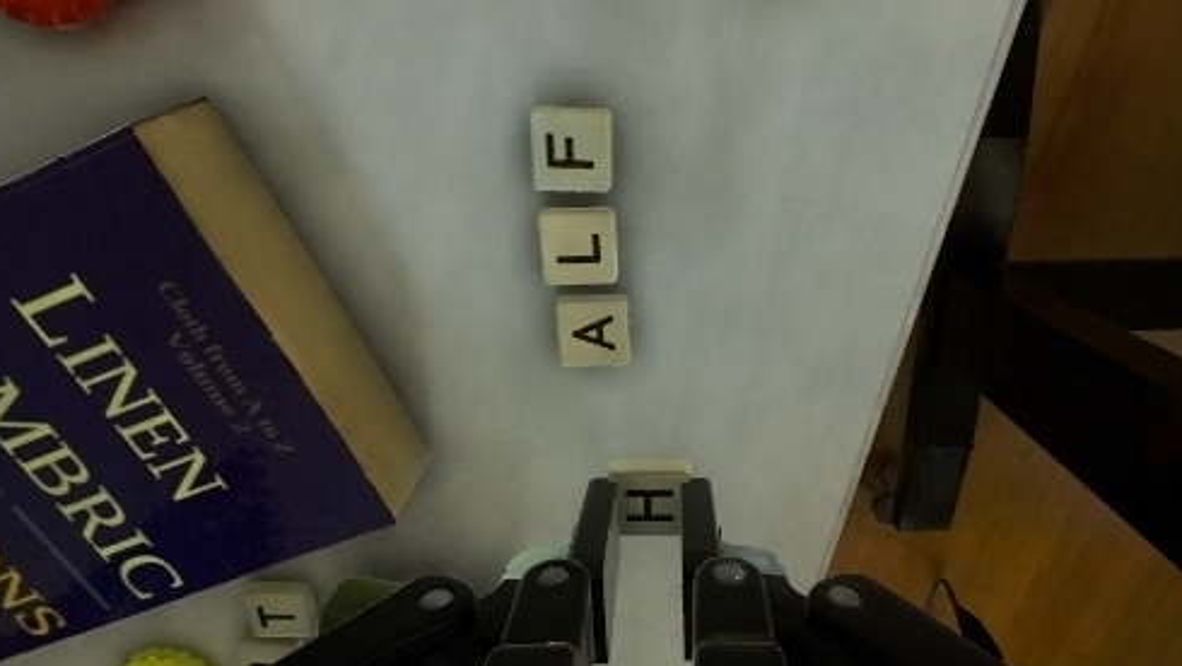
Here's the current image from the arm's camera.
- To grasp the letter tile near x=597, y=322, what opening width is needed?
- Around 0.8 inches
